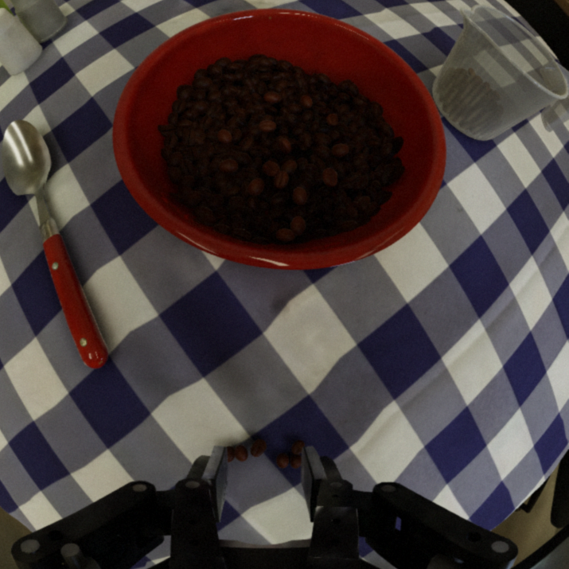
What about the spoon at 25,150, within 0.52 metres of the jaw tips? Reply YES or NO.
YES
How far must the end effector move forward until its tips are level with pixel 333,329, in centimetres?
About 2.5 centimetres, forward only.
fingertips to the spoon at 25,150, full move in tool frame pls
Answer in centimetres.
Shift 17.7 centimetres left, 19.3 centimetres up and 1.1 centimetres forward.
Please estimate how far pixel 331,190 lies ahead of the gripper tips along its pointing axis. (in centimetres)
About 1.5 centimetres along the axis.
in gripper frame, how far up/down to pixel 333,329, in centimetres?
The up/down offset of pixel 333,329 from the tool axis, in the end effector's frame, is 6.6 centimetres up.
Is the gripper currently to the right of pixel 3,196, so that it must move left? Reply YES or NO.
YES
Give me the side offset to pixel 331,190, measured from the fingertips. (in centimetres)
Approximately 3.7 centimetres right.
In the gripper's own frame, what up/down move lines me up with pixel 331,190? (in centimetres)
For the arm to point straight at pixel 331,190, its up/down shift in gripper coordinates is 14.4 centimetres up.
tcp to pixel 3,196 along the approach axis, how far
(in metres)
Around 0.020 metres to go.
